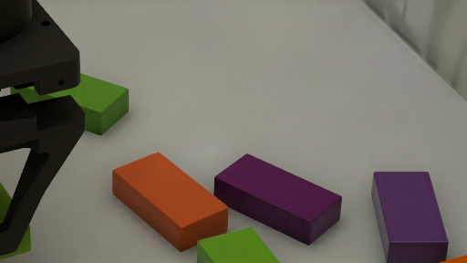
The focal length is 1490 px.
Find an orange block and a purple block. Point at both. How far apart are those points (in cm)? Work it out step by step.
Orange block: at (170, 197), depth ≈ 71.4 cm
Purple block: at (415, 239), depth ≈ 69.4 cm
Offset in the image plane ≈ 11.7 cm
Depth offset = 71.4 - 69.4 = 2.0 cm
Total distance = sqrt(offset in the image plane^2 + depth offset^2) = sqrt(11.7^2 + 2.0^2) = 11.9 cm
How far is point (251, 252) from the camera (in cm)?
68.1
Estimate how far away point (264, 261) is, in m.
0.676
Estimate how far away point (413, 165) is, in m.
0.772
